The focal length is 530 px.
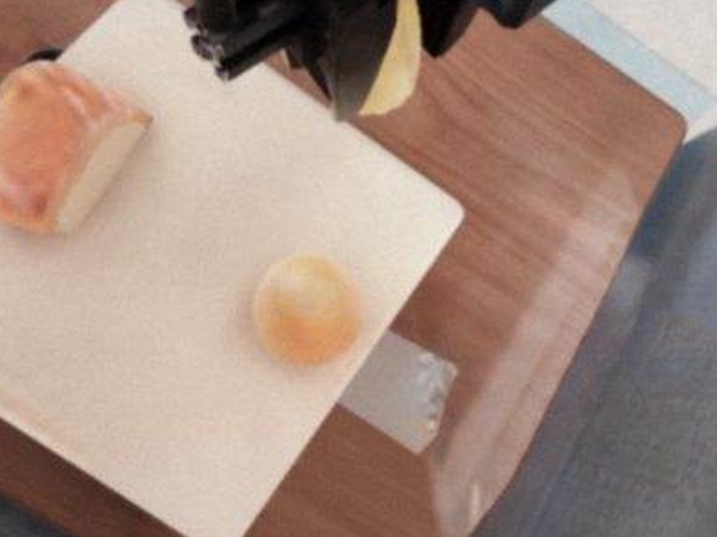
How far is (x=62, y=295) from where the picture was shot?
18.2 centimetres

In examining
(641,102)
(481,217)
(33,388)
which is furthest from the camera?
(641,102)

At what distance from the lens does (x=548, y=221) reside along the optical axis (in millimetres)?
306

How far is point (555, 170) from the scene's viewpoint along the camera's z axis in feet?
1.031

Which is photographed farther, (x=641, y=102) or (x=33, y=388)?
(x=641, y=102)

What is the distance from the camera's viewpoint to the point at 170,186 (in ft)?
0.632

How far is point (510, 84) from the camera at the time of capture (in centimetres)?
32.6

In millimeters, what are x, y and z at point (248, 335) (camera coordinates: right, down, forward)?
(-35, 23, 182)

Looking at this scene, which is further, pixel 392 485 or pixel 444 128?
pixel 444 128

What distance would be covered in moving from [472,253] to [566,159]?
0.088m

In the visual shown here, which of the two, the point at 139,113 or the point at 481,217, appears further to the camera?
the point at 481,217

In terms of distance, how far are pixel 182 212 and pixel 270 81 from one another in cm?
5.8

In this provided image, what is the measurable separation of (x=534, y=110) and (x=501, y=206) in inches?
2.67

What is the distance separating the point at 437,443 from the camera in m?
0.271

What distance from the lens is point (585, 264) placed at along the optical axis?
301 mm

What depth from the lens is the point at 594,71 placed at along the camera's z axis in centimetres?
33.3

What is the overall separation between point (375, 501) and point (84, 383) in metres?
0.152

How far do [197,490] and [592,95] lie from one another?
1.020ft

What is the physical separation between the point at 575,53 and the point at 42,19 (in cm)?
30.2

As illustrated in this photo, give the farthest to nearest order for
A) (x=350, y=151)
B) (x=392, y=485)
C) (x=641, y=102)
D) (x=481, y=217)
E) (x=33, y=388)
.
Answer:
(x=641, y=102)
(x=481, y=217)
(x=392, y=485)
(x=350, y=151)
(x=33, y=388)

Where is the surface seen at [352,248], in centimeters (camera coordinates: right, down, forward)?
(-0.1, -0.6, 19.2)

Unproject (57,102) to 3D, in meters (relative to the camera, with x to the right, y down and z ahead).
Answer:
(-0.084, -0.046, 0.169)

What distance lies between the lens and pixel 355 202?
0.196 metres
